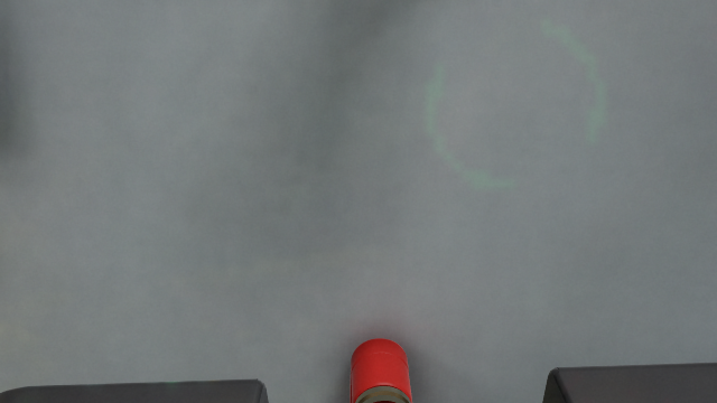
> I need the depth offset of the surface at 292,385 relative to the surface at 183,2, please.
3.7 centimeters
> i need the depth for the surface at 174,347
16.2 centimeters
> Could you estimate how far the surface at 455,390 is from the camera?
16.9 centimeters
> Estimate depth: the surface at 299,322.
16.0 centimeters
> How far off is the surface at 492,221 from the surface at 299,322?
4.6 centimeters
> Please tell me the depth of the surface at 664,219 as seen from the camera.
15.1 centimeters
> What's the camera's distance to the surface at 492,221?
15.0 centimeters
